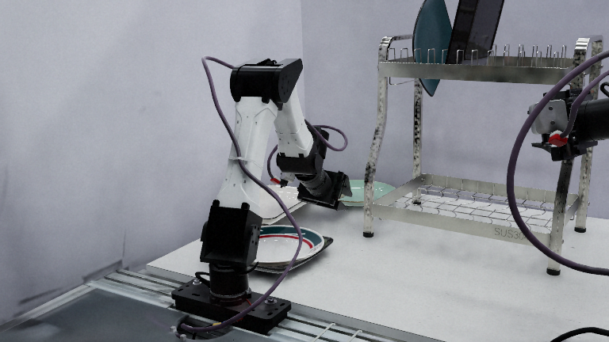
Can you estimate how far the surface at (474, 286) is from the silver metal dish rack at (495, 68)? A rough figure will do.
I'd say 16 inches.
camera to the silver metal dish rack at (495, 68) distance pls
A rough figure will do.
The silver metal dish rack at (495, 68) sits about 44 inches away.
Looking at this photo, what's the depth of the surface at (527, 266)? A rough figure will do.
46 inches or so.
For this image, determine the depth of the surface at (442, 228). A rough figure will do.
I'd estimate 49 inches.
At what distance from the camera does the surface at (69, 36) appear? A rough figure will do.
It's about 41 inches away.
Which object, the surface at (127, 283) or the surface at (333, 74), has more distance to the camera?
The surface at (333, 74), by depth.
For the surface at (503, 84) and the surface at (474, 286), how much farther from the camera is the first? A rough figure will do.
It's 17 inches deeper.
